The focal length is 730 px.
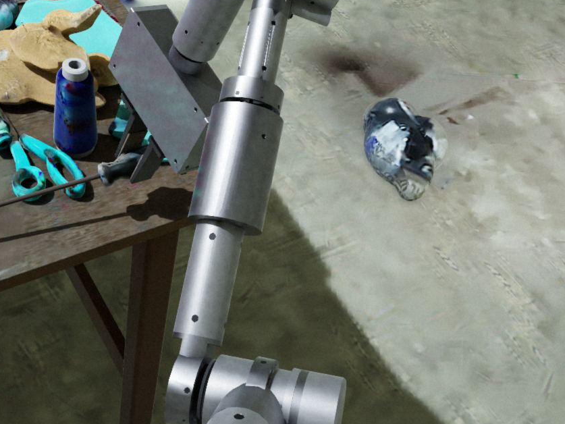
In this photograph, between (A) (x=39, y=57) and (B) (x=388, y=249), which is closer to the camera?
(A) (x=39, y=57)

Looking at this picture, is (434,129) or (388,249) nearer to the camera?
(388,249)

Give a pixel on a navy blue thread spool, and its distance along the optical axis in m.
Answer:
(78, 78), 0.814 m

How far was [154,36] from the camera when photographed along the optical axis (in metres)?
0.71

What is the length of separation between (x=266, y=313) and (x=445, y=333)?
17.82 inches

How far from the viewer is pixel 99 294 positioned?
1.41m

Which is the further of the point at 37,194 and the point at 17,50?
the point at 17,50

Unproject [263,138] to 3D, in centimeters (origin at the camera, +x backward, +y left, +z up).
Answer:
(-56.7, 1.5, 5.7)

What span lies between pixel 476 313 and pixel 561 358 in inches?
9.09

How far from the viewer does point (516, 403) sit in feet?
5.71

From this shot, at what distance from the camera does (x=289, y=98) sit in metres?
2.31

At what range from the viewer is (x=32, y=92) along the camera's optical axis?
0.91 meters

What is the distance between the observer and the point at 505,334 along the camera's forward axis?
1.87 meters

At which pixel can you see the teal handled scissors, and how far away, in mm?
[50, 152], 865 mm

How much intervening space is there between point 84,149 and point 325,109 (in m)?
1.50

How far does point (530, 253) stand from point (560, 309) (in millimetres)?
187

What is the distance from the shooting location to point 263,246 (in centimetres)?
190.1

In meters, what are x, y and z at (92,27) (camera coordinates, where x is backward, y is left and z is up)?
(-1.034, 0.268, 0.261)

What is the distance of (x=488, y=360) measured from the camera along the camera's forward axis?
5.925ft
